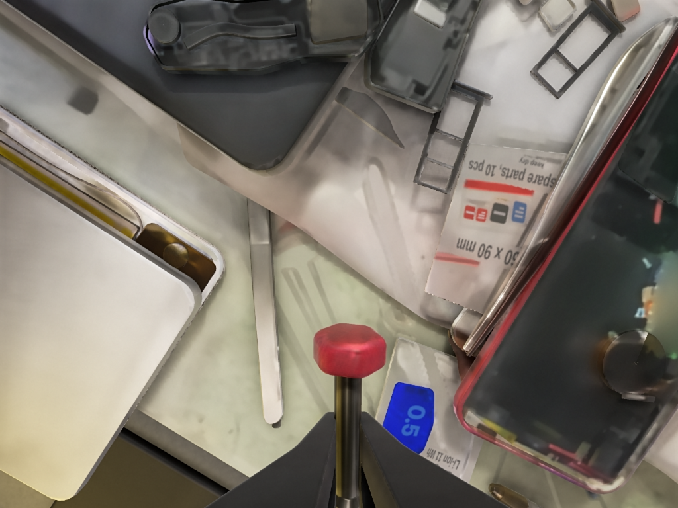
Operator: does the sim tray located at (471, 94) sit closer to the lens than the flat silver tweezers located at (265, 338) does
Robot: Yes
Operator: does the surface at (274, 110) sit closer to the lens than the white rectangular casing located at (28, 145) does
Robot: Yes
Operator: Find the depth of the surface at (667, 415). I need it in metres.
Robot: Around 0.135 metres
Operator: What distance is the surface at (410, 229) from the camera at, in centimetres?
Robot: Around 14.2 centimetres
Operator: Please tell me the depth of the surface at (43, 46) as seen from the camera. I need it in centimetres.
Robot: Around 14.0 centimetres
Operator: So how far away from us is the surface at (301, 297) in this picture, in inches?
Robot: Around 6.1 inches
